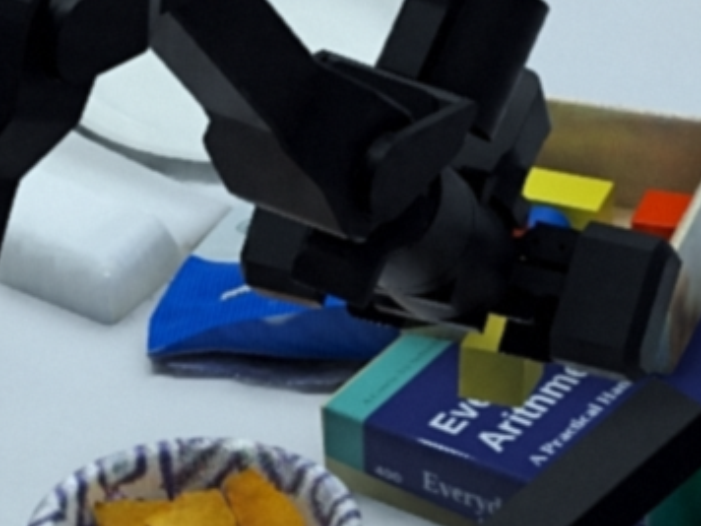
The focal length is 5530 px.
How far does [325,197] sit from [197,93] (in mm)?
69

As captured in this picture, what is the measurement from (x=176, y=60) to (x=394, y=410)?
46.2 centimetres

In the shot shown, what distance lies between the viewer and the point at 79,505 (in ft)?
8.270

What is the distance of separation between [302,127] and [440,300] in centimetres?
16.4

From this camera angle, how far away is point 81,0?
1.969 meters

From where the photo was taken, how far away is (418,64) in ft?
7.374

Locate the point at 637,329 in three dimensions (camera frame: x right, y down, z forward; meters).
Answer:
(0.120, 0.028, 2.323)

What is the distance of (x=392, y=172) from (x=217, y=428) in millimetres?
443

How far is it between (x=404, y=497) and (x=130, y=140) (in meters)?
0.332

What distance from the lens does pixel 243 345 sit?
264.8cm

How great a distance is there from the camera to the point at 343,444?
2.560 m

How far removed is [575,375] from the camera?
2572 mm

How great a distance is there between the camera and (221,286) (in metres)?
2.671

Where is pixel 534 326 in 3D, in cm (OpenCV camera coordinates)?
(7.9, 2.7, 236.8)

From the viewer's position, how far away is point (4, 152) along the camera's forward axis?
1987mm

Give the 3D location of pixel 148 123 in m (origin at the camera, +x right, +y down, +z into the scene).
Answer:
(-0.104, -0.072, 2.840)

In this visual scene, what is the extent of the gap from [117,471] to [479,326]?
264 millimetres

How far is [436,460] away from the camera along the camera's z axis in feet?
8.298
